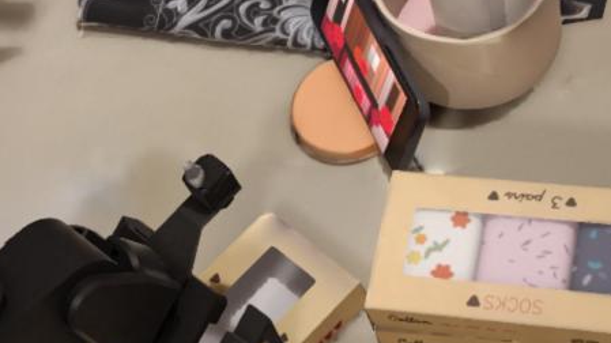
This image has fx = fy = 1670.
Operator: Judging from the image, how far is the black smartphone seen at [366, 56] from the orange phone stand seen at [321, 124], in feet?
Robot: 0.2ft
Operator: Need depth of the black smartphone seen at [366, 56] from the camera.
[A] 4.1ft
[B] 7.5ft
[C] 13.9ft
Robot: A
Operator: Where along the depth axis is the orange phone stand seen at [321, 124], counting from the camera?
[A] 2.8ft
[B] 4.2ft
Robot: B
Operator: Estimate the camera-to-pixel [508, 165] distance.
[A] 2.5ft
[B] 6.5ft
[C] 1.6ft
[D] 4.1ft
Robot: D
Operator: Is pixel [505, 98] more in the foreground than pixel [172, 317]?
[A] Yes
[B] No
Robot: B
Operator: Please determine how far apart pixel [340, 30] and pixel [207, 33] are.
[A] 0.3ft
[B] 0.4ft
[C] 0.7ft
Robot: B
